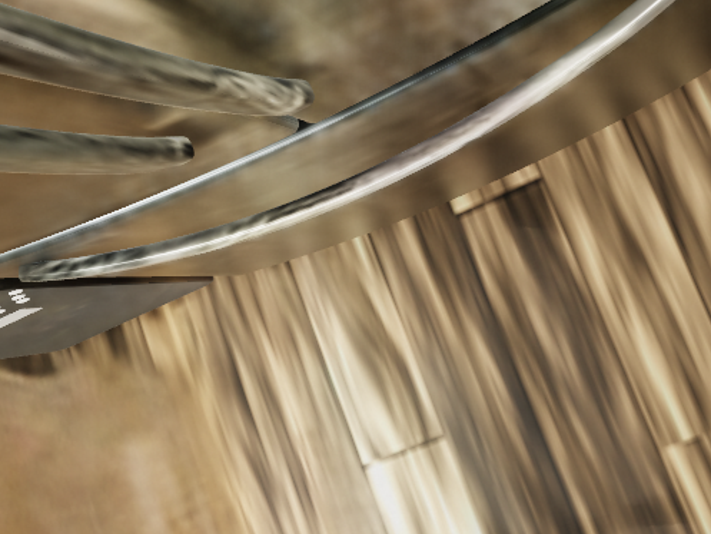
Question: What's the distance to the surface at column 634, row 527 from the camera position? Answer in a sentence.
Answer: The surface at column 634, row 527 sits 1.40 m from the camera.

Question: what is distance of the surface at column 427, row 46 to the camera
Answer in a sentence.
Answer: Looking through the camera, the surface at column 427, row 46 is about 0.73 m away.

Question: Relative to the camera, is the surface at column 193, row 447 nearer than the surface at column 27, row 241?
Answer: No

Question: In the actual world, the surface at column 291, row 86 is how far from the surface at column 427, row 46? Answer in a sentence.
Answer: The 3D distance between the surface at column 291, row 86 and the surface at column 427, row 46 comes to 0.16 m.

